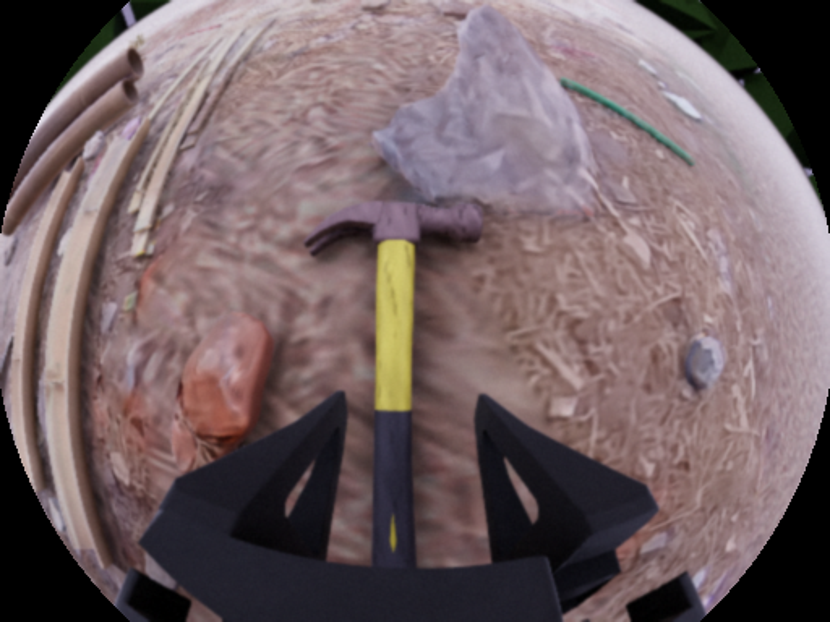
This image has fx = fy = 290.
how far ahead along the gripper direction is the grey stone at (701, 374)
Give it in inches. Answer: 1.1 inches.
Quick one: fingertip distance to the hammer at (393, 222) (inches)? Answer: 4.1 inches.
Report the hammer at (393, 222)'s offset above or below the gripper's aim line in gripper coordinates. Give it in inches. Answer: Up 2.4 inches.
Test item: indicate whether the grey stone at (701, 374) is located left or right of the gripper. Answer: Right.
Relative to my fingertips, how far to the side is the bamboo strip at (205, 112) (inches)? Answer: Left 9.6 inches.
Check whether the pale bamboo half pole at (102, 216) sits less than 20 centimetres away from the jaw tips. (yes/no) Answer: No.
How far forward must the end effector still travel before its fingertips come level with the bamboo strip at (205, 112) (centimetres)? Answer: 20.9 centimetres.
